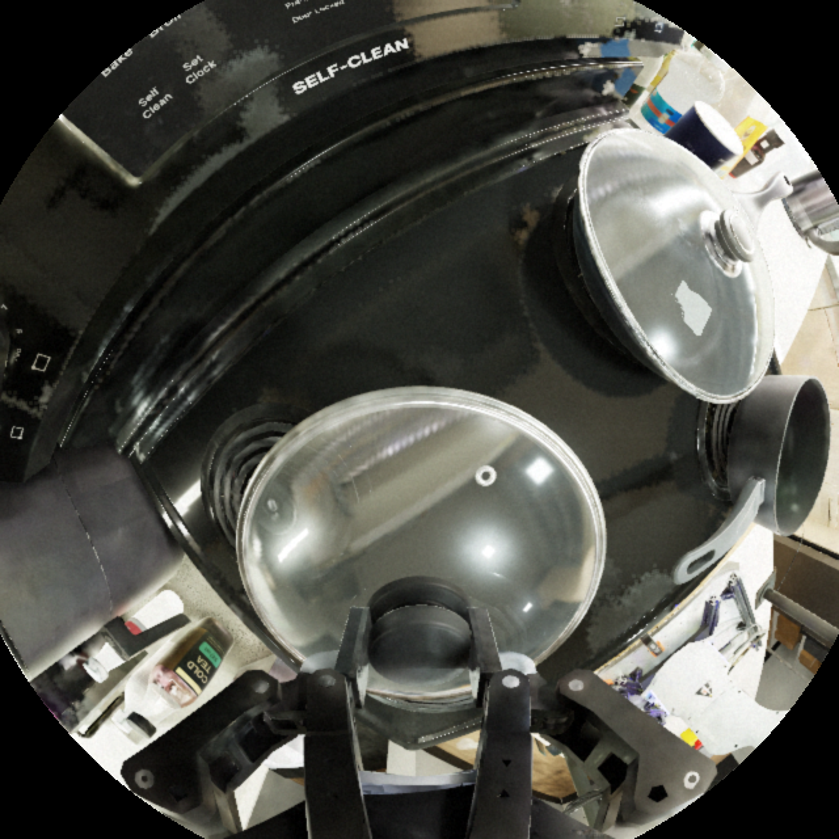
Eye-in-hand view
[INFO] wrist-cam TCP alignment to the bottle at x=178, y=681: 0.280 metres to the left and 0.228 metres down
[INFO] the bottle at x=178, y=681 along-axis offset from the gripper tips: 0.078 metres
